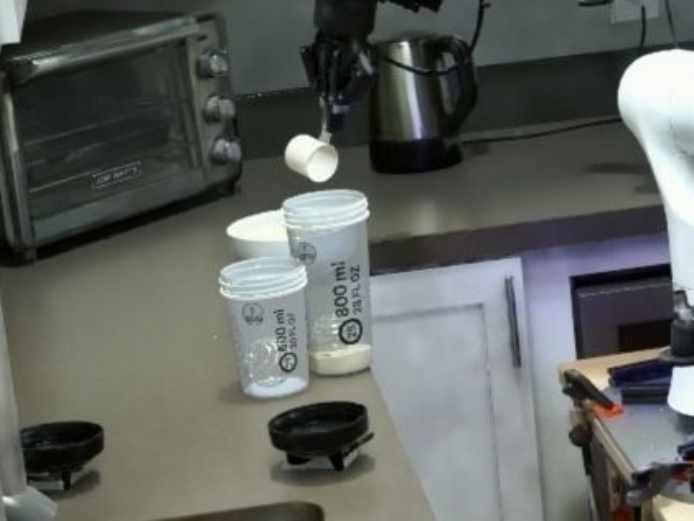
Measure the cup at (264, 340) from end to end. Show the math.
Real span ≈ 15.4 cm
Edges: (262, 257), (266, 397)
Span in the image = √((266 − 262)² + (397 − 257)²) = 140 px
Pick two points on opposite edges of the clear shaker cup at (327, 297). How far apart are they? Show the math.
Real span ≈ 20.0 cm
Edges: (324, 191), (330, 374)
Span in the image = √((330 − 324)² + (374 − 191)²) = 183 px
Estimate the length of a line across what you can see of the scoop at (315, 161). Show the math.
Real span ≈ 6.0 cm
Edges: (302, 135), (324, 179)
Span in the image = √((324 − 302)² + (179 − 135)²) = 49 px
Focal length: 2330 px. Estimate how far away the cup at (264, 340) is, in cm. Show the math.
Distance = focal length × real span / span in the image = 2330 × 15.4 / 140 = 256.3 cm
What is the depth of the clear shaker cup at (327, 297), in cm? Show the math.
Distance = focal length × real span / span in the image = 2330 × 20.0 / 183 = 254.6 cm
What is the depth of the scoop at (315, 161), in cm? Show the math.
Distance = focal length × real span / span in the image = 2330 × 6.0 / 49 = 285.3 cm
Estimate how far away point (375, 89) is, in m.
3.47
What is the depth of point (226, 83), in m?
3.40
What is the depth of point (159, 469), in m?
2.27
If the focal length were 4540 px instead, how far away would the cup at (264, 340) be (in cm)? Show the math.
Distance = focal length × real span / span in the image = 4540 × 15.4 / 140 = 499.4 cm
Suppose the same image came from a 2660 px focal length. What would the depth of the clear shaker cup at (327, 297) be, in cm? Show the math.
Distance = focal length × real span / span in the image = 2660 × 20.0 / 183 = 290.7 cm
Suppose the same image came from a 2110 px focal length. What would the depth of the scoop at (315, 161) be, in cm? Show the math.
Distance = focal length × real span / span in the image = 2110 × 6.0 / 49 = 258.4 cm
